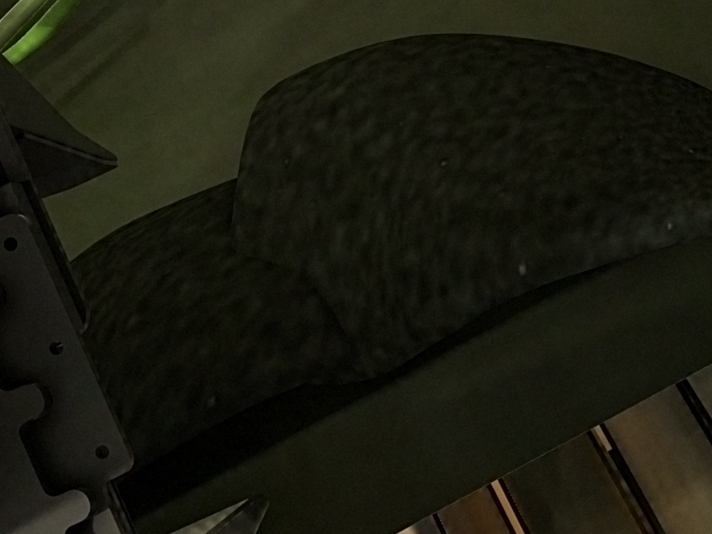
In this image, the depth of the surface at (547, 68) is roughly 63.6 centimeters.
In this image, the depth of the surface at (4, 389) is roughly 52.0 centimeters.
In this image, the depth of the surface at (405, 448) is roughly 64.8 centimeters.
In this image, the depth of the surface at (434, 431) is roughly 64.8 centimeters.
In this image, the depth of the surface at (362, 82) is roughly 63.9 centimeters.
